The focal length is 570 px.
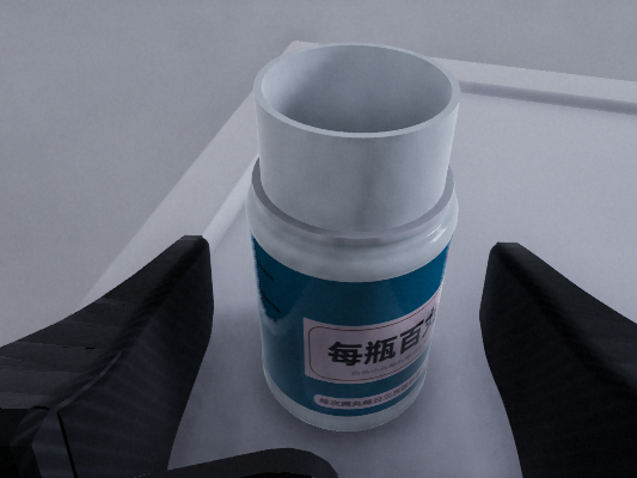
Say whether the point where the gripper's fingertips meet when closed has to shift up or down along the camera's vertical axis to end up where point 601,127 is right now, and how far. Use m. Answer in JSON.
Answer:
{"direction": "up", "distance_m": 0.050}

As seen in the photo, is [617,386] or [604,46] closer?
[617,386]

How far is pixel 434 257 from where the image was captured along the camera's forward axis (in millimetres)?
91

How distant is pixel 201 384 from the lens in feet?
0.413

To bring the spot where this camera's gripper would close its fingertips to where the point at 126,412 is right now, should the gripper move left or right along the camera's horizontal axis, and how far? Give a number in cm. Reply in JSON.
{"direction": "left", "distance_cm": 3.2}

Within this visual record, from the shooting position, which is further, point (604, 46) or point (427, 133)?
point (604, 46)

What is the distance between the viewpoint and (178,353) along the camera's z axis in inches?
4.07

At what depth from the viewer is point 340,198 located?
0.080 metres

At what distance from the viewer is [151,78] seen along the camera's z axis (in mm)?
292

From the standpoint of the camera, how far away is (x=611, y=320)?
0.283 ft

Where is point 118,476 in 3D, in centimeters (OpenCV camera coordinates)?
(-2.6, 3.0, 7.4)

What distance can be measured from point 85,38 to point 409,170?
24.6 cm

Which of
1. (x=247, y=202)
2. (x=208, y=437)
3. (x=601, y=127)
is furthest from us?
(x=601, y=127)

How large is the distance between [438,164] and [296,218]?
22mm

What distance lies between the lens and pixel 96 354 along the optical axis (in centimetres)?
7.3

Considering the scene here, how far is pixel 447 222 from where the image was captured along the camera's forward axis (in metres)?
0.091

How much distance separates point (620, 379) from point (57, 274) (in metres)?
0.357

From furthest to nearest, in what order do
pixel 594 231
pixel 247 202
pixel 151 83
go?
pixel 151 83 → pixel 594 231 → pixel 247 202

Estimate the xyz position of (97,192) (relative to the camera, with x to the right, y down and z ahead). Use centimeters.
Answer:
(-12.7, -2.6, 33.0)

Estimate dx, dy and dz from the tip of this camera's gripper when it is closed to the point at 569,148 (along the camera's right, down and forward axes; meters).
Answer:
(0.081, -0.040, 0.073)

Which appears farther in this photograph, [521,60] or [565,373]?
[521,60]

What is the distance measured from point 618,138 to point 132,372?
0.191 meters

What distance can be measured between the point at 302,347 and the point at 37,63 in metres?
0.244

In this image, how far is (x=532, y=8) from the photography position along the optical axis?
304 millimetres

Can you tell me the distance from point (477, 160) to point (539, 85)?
0.199 ft

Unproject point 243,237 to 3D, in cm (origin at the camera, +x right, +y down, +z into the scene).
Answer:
(-2.1, -0.1, 16.3)

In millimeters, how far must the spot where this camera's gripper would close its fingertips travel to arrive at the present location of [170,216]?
65
